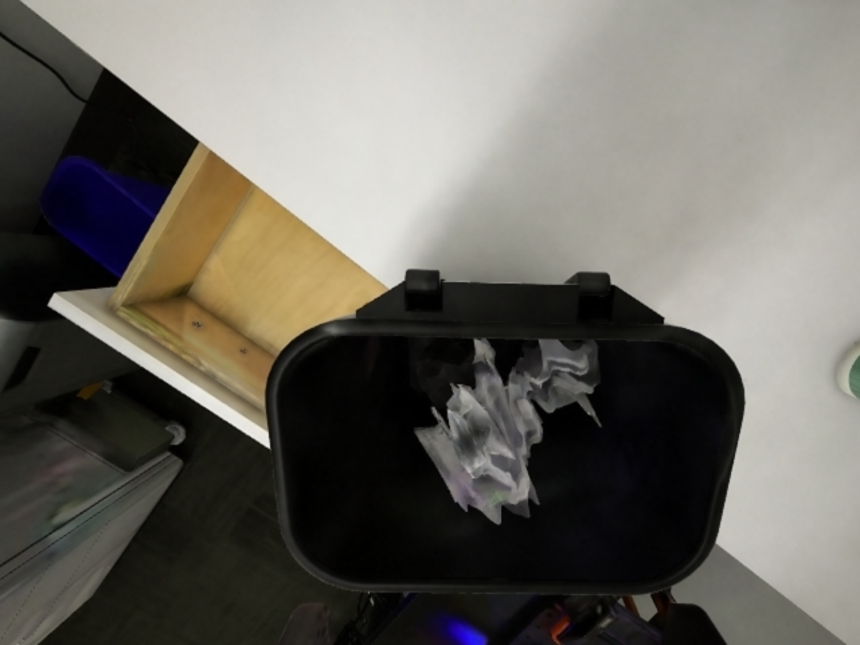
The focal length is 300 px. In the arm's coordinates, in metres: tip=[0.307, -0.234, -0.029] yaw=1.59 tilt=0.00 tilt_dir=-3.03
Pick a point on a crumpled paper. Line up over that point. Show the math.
Crumpled paper: at (468, 465)
Where the gripper would land: (483, 439)
Gap right in the image ≈ -0.008 m
Gap up in the image ≈ -0.008 m
Image right, in the arm's axes = (cos(yaw), sin(yaw)) = (cos(1.59), sin(1.59)) = (-0.019, 1.000)
Image up, in the arm's axes = (-sin(yaw), cos(yaw)) = (-1.000, -0.019)
Move = gap right × image right + gap up × image up = -0.008 × (-0.019, 1.000) + (-0.008) × (-1.000, -0.019) = (0.008, -0.008) m
New position = tip + move = (0.307, -0.234) + (0.008, -0.008) = (0.315, -0.242) m
Length of the move = √(0.008² + (-0.008)²) = 0.011 m
Already lined up (within 0.02 m)? 0.011 < 0.02, so yes
